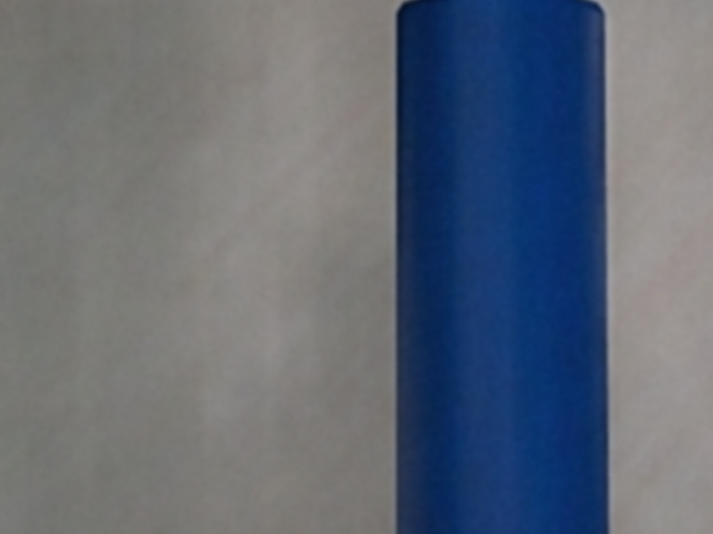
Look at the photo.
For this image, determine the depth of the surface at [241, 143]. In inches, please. Approximately 7.6 inches.
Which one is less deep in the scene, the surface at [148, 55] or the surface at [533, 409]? The surface at [533, 409].
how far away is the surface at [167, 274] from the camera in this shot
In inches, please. Approximately 7.6 inches.
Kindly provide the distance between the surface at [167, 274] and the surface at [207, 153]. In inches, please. Approximately 0.8 inches.
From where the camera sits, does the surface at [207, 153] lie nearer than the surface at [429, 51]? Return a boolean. False
